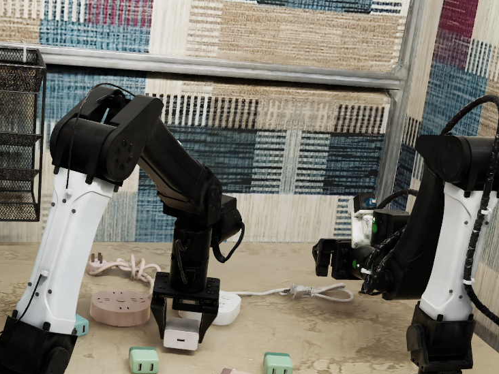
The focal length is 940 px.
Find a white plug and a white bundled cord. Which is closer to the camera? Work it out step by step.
White plug: pixel (179, 327), depth ~ 149.4 cm
White bundled cord: pixel (305, 289), depth ~ 177.4 cm
Compare the depths: 149.4 < 177.4
Answer: white plug
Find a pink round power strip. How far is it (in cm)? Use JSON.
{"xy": [122, 303], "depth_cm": 158.8}
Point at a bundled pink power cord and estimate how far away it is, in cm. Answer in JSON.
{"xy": [97, 265], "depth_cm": 175.6}
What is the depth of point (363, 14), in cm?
195.7
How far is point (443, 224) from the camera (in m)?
1.326
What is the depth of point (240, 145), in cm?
200.2
